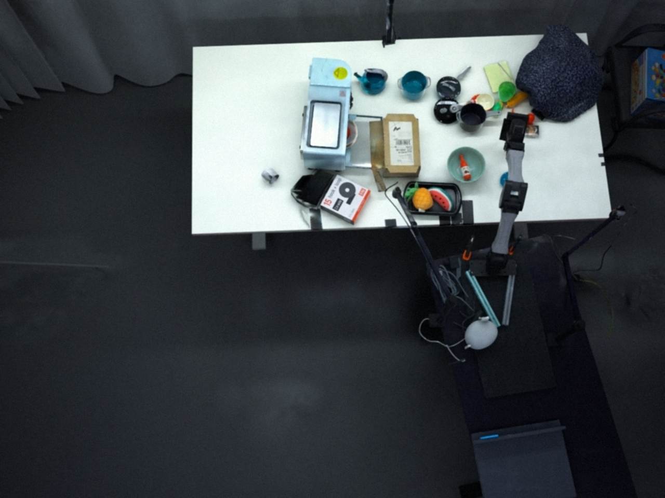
I want to know how far the blue kettle @ 374,81 is from the camera. Measure in feet.
=> 12.8
How far away from the viewer does the brown cardboard box @ 399,154 sit in feet?
=> 12.0
Give me the range from the camera to the spot at pixel 185,376. Measure in feet.
=> 14.1
Estimate, in the real 3D scene, the distance from the blue kettle @ 374,81 to the office chair @ 620,72. Measure in feet.
=> 4.3
how far is it the brown cardboard box @ 399,154 to the spot at pixel 535,224
Measure in feet.
=> 3.9
